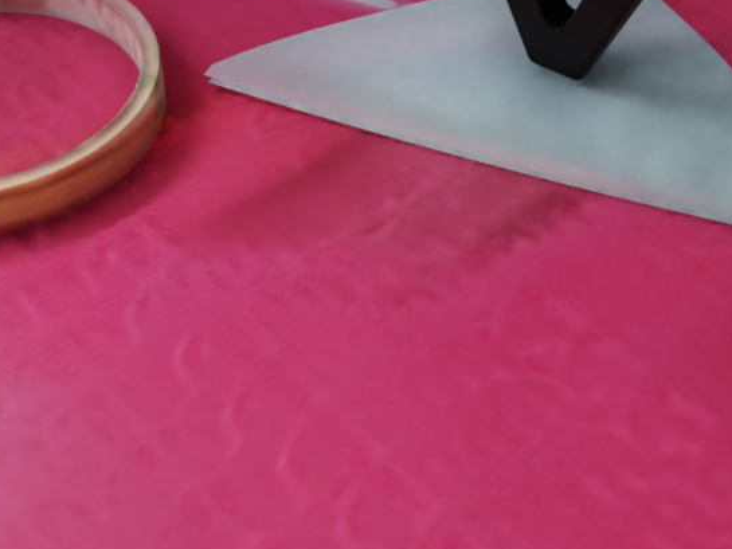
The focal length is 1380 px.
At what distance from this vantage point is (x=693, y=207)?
0.294 metres

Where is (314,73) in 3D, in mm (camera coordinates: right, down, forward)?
(-12, -48, 324)

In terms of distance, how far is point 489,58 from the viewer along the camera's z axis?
1.082 feet

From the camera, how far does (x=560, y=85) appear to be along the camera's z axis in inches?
12.72

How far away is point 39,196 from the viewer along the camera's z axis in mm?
288

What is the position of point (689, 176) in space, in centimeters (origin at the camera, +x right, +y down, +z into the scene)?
(7.2, -2.2, 30.1)

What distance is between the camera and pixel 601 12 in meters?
0.299

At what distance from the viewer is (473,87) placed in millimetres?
322

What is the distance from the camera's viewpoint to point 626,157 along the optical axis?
1.001ft

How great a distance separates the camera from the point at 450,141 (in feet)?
1.011

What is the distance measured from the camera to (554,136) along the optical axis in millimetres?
310
